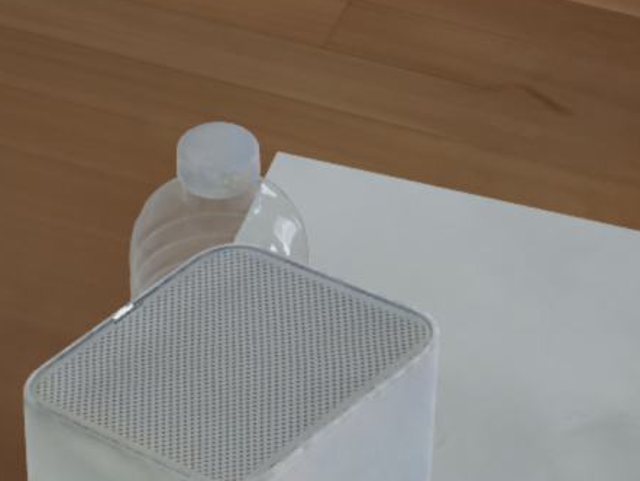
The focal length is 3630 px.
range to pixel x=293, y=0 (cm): 255
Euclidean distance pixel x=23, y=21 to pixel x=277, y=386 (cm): 143
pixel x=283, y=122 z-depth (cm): 246
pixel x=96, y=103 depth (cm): 247
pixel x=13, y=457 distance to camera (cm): 223
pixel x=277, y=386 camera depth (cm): 113
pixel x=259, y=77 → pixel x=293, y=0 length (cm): 8
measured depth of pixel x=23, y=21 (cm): 253
